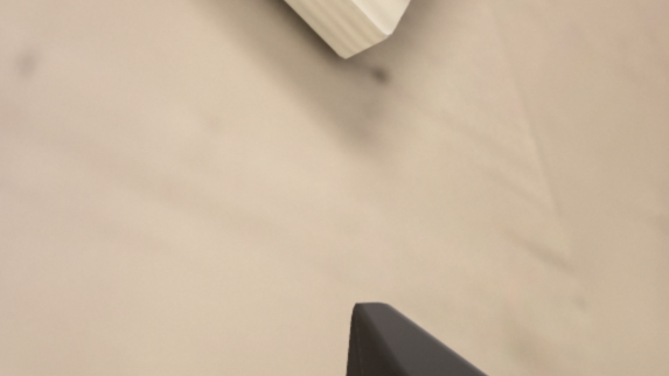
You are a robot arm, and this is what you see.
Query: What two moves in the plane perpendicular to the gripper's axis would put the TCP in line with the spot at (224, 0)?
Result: 0.9 inches right, 0.9 inches down
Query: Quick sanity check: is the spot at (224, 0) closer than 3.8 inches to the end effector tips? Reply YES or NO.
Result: NO
